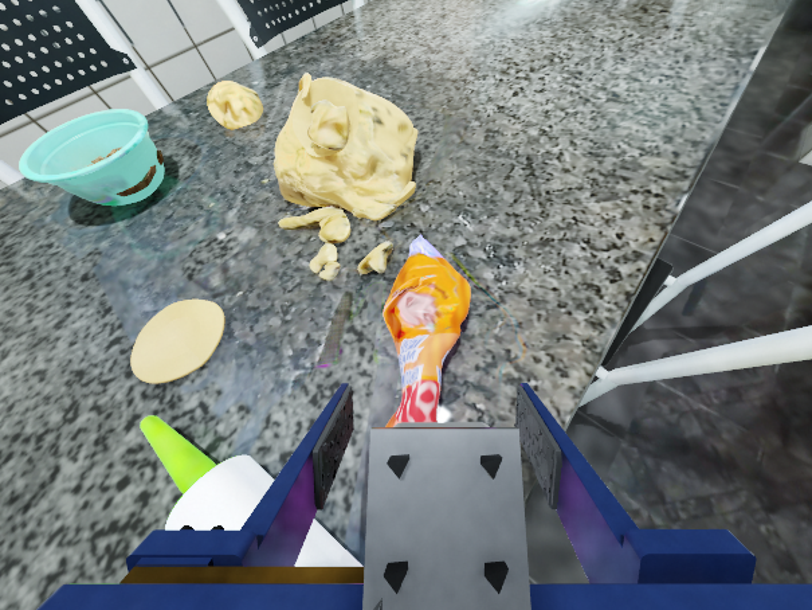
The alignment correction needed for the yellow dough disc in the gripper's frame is 21 cm to the left and 1 cm up.
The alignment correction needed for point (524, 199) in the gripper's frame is 10 cm to the right and 13 cm up.
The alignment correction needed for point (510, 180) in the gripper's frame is 9 cm to the right and 15 cm up.
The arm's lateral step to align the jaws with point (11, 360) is 36 cm to the left.
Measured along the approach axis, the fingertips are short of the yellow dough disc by 10 cm.
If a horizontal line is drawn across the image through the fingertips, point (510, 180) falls above it.
